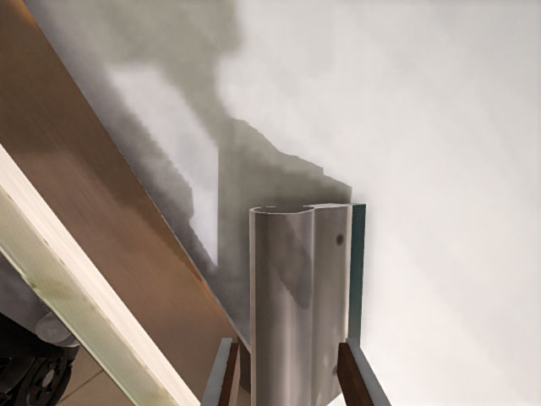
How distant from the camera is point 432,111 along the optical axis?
0.14 m

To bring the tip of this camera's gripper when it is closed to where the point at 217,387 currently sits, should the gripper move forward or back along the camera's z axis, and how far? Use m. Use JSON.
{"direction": "back", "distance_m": 0.019}

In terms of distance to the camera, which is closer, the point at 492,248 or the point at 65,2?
the point at 65,2

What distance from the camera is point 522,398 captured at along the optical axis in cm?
21.0

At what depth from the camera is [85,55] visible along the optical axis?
10.6cm

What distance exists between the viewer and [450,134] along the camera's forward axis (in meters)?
0.15

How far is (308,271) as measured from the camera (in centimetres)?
9.8

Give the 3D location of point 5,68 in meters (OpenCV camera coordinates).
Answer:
(-0.100, -0.051, 0.081)

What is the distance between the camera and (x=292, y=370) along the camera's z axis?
94 millimetres

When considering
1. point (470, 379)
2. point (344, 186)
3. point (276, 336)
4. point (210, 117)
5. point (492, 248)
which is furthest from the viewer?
point (470, 379)

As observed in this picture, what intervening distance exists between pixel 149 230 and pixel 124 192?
2.0 cm

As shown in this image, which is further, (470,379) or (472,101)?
(470,379)

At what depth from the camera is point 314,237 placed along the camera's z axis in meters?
0.11

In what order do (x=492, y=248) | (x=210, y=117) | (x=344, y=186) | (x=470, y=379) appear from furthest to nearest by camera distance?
(x=470, y=379), (x=492, y=248), (x=344, y=186), (x=210, y=117)

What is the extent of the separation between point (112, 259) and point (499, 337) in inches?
11.91

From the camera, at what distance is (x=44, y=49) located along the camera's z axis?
3.25 inches

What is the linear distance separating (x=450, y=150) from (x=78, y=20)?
0.23 m

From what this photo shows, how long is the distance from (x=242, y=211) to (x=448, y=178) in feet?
0.48

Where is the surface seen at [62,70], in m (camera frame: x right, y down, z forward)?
(-0.081, -0.052, 0.084)

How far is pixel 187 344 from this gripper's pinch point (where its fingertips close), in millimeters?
58

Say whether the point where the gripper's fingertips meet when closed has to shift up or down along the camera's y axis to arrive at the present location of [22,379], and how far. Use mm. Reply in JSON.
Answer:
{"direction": "down", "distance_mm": 146}

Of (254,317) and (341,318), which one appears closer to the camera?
(254,317)

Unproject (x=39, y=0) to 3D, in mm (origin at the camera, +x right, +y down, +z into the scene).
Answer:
(-106, -93, 100)

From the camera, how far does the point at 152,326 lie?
10.7 centimetres

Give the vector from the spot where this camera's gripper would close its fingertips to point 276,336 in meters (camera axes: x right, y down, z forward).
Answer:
(-0.004, -0.004, 0.007)

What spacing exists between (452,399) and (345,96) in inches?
10.75

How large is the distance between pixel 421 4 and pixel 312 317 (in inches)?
7.55
